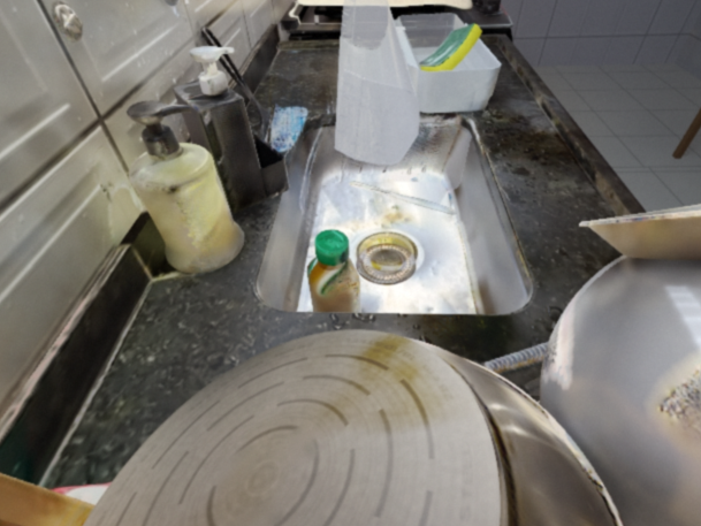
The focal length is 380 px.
Q1. Find the depth of the sink drain strainer at (386, 265). Answer in m.
A1. Roughly 0.587 metres.

Q2. Find the depth of the yellowish soap pump bottle at (184, 213). Answer in m.
A2. Roughly 0.366 metres.

Q3. Find the depth of point (389, 300). Answer in m.
A3. Roughly 0.543 metres.

Q4. Find the depth of point (59, 509). Answer in m.
A4. Roughly 0.210 metres.

Q5. Find the depth of the white plastic container at (457, 97). Answer in m.
A5. Roughly 0.642 metres.

Q6. Find the depth of the long translucent container at (363, 83). Answer in m.
A6. Roughly 0.458 metres.

Q7. From the camera, how far is point (423, 375)? Answer in m.
A7. Roughly 0.189 metres.

Q8. Find the real distance, not the image one, between point (59, 509) and the long translucent container at (363, 83). Answer in m.
A8. Roughly 0.460 metres.

